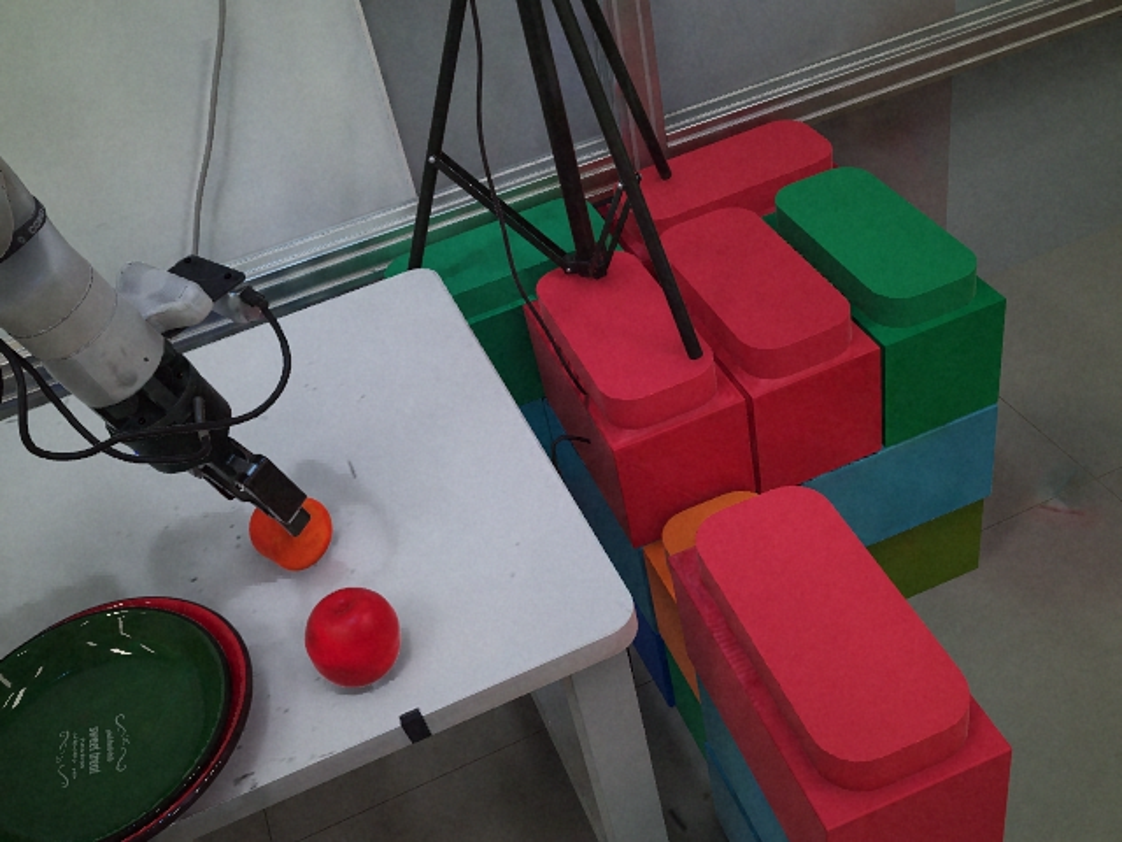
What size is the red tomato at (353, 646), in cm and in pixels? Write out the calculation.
Actual size: about 7.5 cm
Endpoints: (353, 588), (353, 687)
Apparent size = 687 - 588 = 99 px
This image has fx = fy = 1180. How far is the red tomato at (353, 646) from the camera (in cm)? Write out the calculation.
Depth = focal length * actual size / apparent size = 1180 * 7.5 / 99 = 89.4 cm
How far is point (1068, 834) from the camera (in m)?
1.288
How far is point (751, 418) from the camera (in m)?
1.252
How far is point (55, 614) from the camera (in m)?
1.044
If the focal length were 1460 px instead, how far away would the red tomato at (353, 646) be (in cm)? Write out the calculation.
Depth = focal length * actual size / apparent size = 1460 * 7.5 / 99 = 110.6 cm
